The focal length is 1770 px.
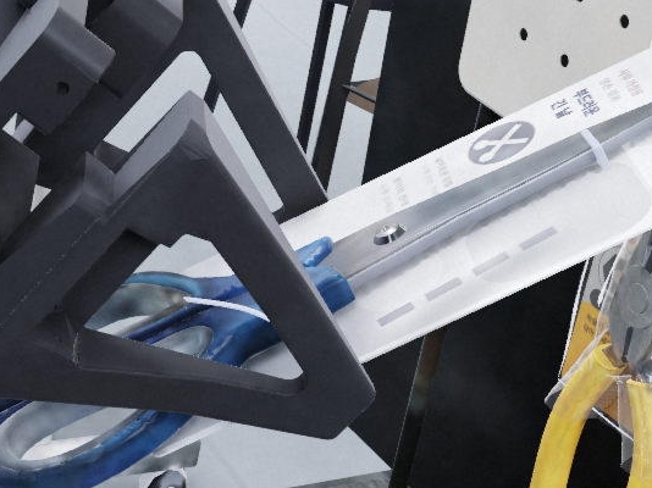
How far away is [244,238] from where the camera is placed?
0.328 metres

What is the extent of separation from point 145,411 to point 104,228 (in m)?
0.062

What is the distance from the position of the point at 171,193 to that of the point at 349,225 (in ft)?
0.331

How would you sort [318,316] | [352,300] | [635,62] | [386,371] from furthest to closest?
[386,371] → [635,62] → [352,300] → [318,316]

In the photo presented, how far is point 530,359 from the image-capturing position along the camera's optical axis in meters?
0.888

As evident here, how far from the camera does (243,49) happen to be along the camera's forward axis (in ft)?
1.341

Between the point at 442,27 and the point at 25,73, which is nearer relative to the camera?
the point at 25,73

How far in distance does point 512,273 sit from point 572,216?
19 millimetres

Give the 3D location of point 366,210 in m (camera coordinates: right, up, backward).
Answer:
(0.010, 0.008, -0.412)

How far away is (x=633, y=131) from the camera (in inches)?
14.96

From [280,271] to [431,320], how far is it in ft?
0.131

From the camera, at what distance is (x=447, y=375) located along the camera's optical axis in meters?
0.948

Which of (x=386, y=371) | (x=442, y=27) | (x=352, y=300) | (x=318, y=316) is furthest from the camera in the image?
(x=386, y=371)

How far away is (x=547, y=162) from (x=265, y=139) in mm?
72

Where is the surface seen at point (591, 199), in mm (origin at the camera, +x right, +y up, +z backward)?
(55, 9, -371)

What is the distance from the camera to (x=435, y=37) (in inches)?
36.26

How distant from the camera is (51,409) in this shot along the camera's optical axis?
391mm

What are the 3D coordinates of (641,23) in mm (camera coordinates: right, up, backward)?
(124, 87, -698)

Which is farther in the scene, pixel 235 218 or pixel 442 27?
pixel 442 27

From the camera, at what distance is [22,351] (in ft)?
1.073

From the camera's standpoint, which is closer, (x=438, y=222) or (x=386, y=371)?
(x=438, y=222)

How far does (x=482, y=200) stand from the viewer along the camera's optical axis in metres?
0.381

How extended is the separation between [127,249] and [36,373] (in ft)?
0.096
